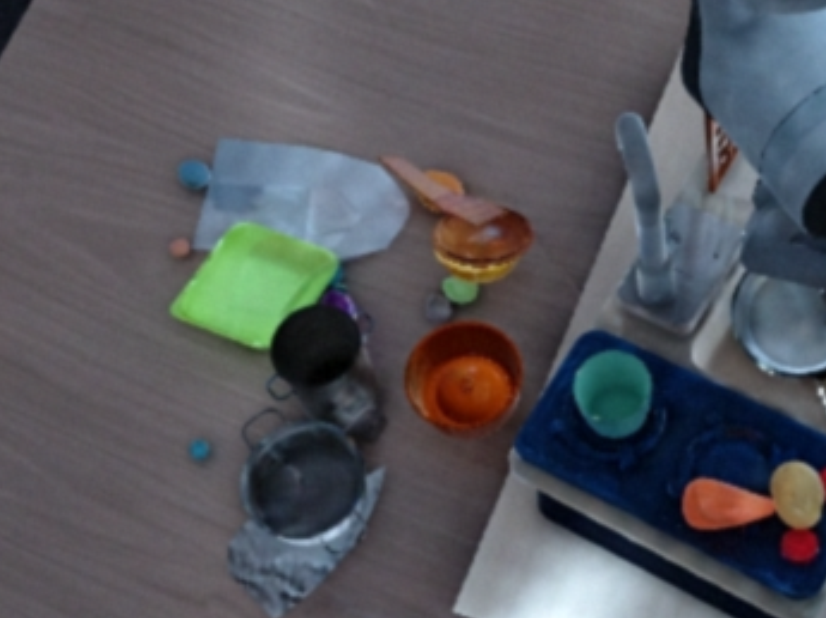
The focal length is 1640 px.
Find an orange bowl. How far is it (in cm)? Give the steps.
Location: (424, 358)
Edges: (463, 320), (463, 438)
Size in the image = 438 − 320 = 118 px
Real size ≈ 9.6 cm
Depth = focal length × real size / size in the image = 1640 × 9.6 / 118 = 133.4 cm
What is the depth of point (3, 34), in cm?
253.8
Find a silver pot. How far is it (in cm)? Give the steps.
Location: (317, 501)
Edges: (241, 481), (365, 481)
Size in the image = 365 − 241 = 124 px
Real size ≈ 9.8 cm
Depth = focal length × real size / size in the image = 1640 × 9.8 / 124 = 129.6 cm
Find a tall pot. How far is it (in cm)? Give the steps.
Location: (343, 389)
Edges: (270, 359), (373, 370)
Size in the image = √((373 − 270)² + (370 − 359)²) = 104 px
Real size ≈ 8.1 cm
Depth = focal length × real size / size in the image = 1640 × 8.1 / 104 = 127.7 cm
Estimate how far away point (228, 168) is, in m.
1.453
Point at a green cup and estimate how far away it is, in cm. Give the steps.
Location: (626, 389)
Edges: (611, 349), (611, 438)
Size in the image = 438 − 349 = 89 px
Real size ≈ 6.1 cm
Depth = focal length × real size / size in the image = 1640 × 6.1 / 89 = 112.4 cm
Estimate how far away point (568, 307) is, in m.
1.338
